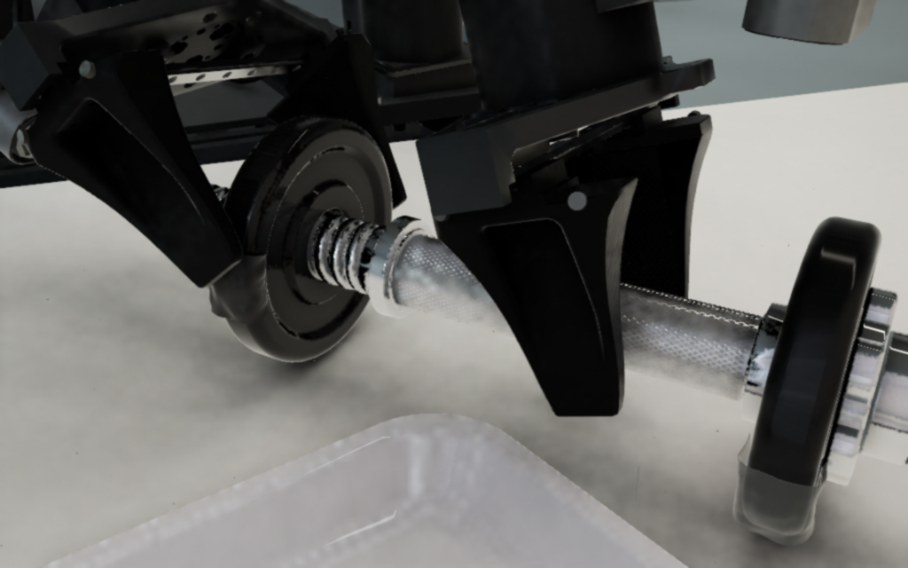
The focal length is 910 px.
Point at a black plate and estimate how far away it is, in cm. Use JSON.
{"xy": [828, 323], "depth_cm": 23.0}
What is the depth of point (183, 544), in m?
0.245
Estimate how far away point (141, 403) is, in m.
0.333
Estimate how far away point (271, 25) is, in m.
0.364
